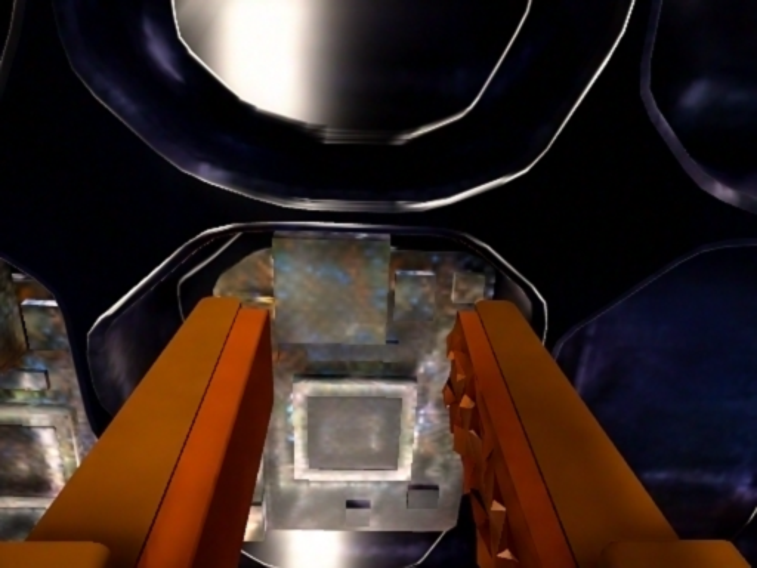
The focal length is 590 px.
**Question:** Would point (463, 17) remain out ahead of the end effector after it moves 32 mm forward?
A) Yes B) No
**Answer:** B) No

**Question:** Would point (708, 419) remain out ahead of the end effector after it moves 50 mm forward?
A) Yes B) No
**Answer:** B) No

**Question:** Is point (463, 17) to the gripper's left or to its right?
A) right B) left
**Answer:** A) right

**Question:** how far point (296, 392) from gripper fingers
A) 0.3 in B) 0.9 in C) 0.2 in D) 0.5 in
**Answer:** B) 0.9 in

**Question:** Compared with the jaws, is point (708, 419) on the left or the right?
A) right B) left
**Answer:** A) right

